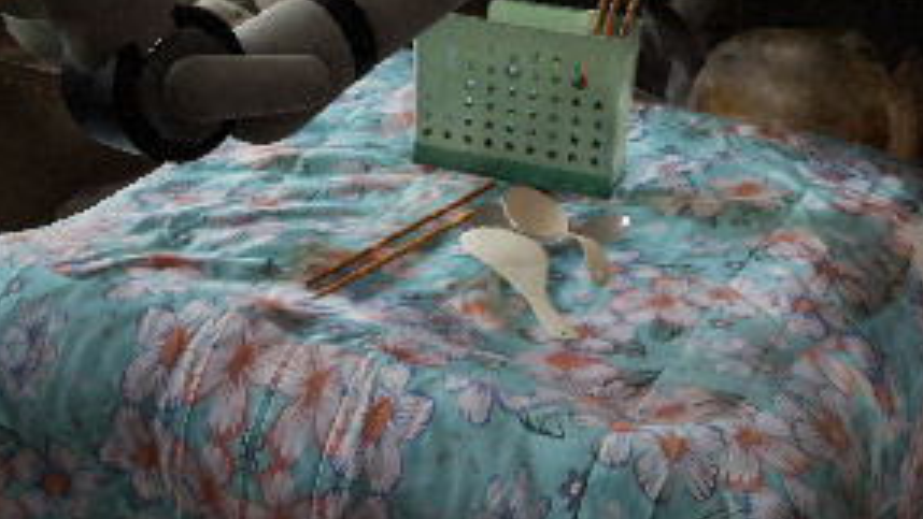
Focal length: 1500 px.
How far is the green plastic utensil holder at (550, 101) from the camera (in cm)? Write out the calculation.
Real span ~ 19.4 cm
Edge pixels: (413, 67), (632, 98)
Span in pixels = sqrt((632 - 413)**2 + (98 - 67)**2) = 221 px
Depth = focal length * real span / span in pixels = 1500 * 19.4 / 221 = 131.7 cm
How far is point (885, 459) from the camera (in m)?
1.098
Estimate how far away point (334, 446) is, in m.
1.005
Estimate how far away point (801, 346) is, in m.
1.083
